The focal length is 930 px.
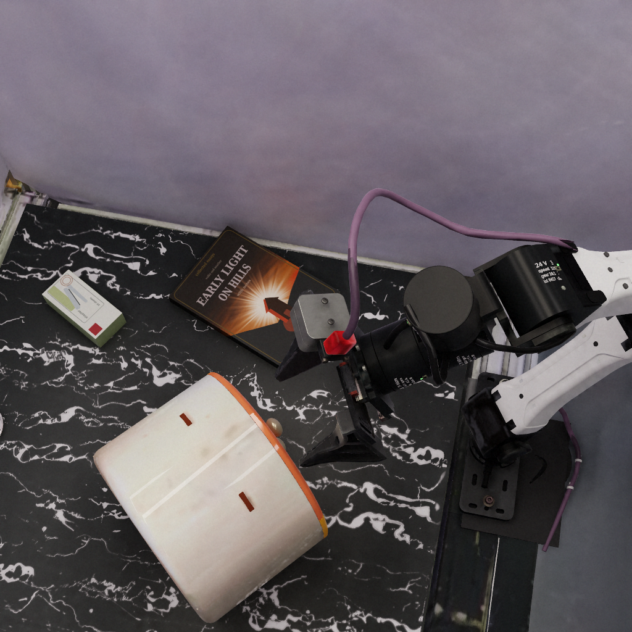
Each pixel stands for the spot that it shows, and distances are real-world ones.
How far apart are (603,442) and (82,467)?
0.706 meters

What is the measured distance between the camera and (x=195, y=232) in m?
1.422

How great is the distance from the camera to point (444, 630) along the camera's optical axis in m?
1.159

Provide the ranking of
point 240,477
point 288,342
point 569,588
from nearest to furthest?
1. point 240,477
2. point 569,588
3. point 288,342

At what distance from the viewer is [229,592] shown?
3.304 ft

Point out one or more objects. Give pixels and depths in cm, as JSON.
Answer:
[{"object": "small white box", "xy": [103, 318], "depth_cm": 131.3}, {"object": "large white drum-shaped container", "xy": [218, 455], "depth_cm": 99.0}]

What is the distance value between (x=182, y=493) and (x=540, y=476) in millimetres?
514

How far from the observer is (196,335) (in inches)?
52.57

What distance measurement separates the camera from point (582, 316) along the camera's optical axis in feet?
2.610

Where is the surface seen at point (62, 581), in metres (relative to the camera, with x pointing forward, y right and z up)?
(1.188, -0.325, -0.340)

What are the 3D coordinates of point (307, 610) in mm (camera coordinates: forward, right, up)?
(1168, -11, -370)

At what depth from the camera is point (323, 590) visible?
46.38 inches

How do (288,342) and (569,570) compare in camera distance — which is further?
(288,342)

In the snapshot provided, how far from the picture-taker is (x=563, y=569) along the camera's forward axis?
1.186 m

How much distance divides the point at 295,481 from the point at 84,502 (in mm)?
373

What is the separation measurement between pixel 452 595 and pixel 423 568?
0.162 ft

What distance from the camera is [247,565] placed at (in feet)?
3.286

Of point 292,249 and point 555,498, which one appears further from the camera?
point 292,249
